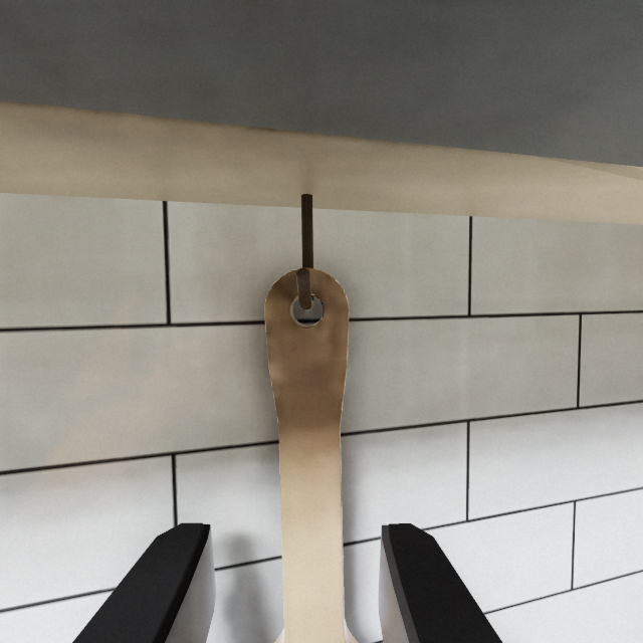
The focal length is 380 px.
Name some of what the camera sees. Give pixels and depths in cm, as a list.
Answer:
- wooden spoon (314, 388): 9.2 cm

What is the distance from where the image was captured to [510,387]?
5.41 inches

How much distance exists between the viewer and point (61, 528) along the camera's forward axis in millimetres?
101

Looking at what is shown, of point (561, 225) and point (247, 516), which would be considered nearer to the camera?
point (247, 516)

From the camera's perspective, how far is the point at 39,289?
0.320 feet

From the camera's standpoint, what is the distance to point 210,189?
3.68 inches

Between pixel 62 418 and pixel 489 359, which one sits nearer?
pixel 62 418

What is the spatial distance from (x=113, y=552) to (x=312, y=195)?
0.113 meters

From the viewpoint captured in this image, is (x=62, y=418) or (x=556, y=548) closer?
(x=62, y=418)

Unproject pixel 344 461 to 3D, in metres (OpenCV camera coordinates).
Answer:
(0.007, 0.045, 0.122)

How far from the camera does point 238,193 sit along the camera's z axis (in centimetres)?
9.7

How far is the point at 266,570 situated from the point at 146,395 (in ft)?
0.217

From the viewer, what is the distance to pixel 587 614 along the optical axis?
6.06 inches

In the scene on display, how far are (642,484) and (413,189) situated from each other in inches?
6.43

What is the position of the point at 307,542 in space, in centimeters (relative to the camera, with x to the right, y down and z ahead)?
(-0.3, 5.6, 9.5)

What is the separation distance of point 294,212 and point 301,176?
0.030m

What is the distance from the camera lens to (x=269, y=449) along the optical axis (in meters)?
0.115

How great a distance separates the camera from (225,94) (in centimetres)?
4.8
